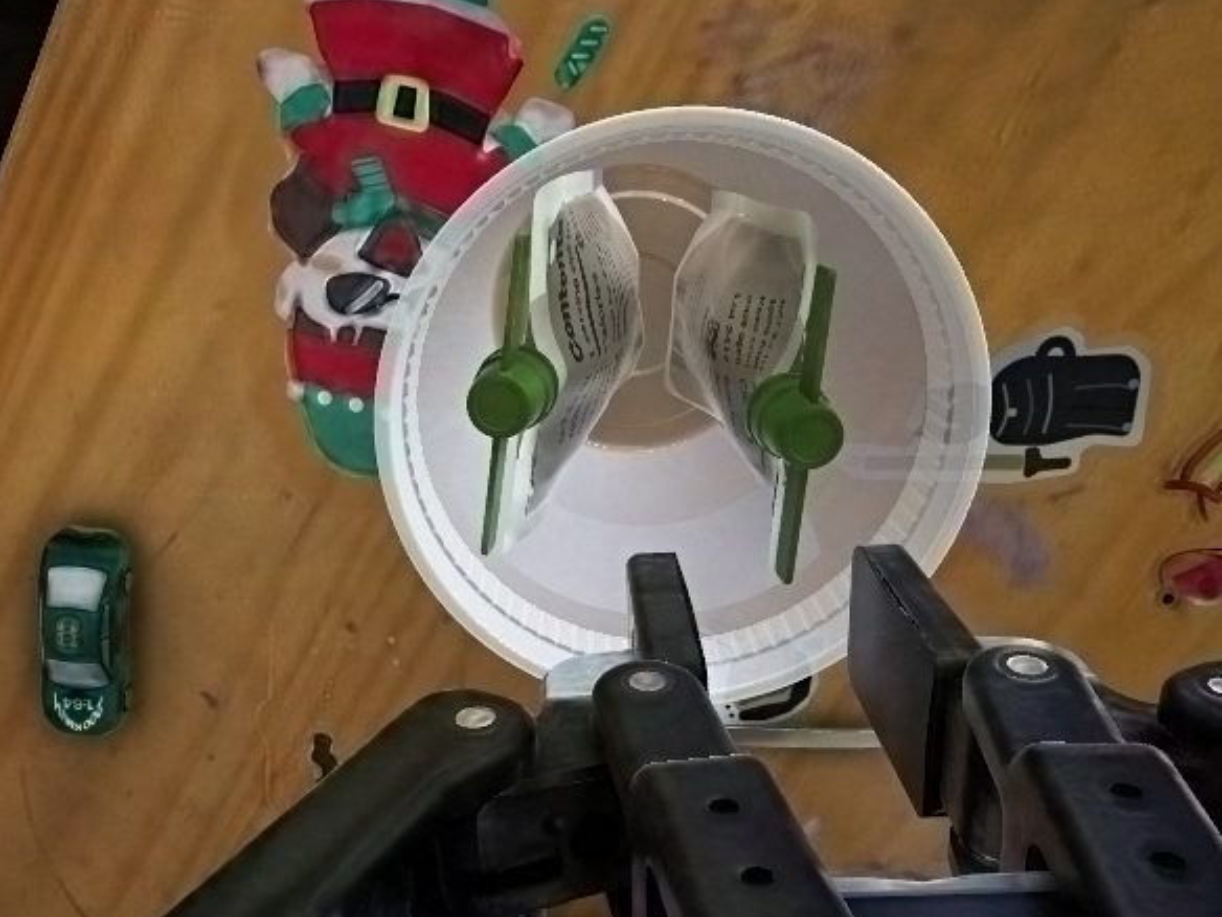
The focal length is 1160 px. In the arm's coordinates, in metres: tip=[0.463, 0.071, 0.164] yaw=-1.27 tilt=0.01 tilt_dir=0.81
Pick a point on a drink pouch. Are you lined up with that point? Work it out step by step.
Drink pouch: pixel (591, 310)
Where the gripper would land: (651, 348)
Error right in the image ≈ -0.020 m
Error up in the image ≈ 0.024 m
Image right, in the arm's axes = (cos(yaw), sin(yaw)) = (cos(-1.27), sin(-1.27)) = (0.296, -0.955)
Image up, in the arm's axes = (-sin(yaw), cos(yaw)) = (0.955, 0.296)
Move = error right × image right + error up × image up = -0.020 × (0.296, -0.955) + 0.024 × (0.955, 0.296) = (0.017, 0.026) m
New position = tip + move = (0.463, 0.071) + (0.017, 0.026) = (0.480, 0.097) m
Length of the move = √(0.017² + 0.026²) = 0.031 m
Lined up (within 0.02 m)? 0.031 ≥ 0.02, so no
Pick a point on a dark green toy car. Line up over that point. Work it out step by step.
Dark green toy car: pixel (80, 696)
Where the gripper would land: (651, 348)
Error right in the image ≈ -0.188 m
Error up in the image ≈ -0.106 m
Image right, in the arm's axes = (cos(yaw), sin(yaw)) = (cos(-1.27), sin(-1.27)) = (0.296, -0.955)
Image up, in the arm's axes = (-sin(yaw), cos(yaw)) = (0.955, 0.296)
Move = error right × image right + error up × image up = -0.188 × (0.296, -0.955) + (-0.106) × (0.955, 0.296) = (-0.157, 0.148) m
New position = tip + move = (0.463, 0.071) + (-0.157, 0.148) = (0.306, 0.219) m
Length of the move = √((-0.157)² + 0.148²) = 0.216 m
Lined up already (within 0.02 m)? 0.216 ≥ 0.02, so no
